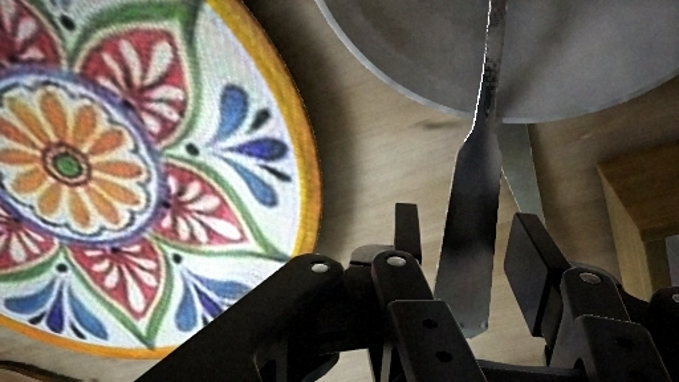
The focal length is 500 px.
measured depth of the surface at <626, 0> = 17 centimeters.
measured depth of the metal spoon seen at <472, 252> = 18 centimeters.
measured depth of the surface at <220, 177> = 25 centimeters.
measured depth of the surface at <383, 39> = 17 centimeters.
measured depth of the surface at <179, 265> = 28 centimeters.
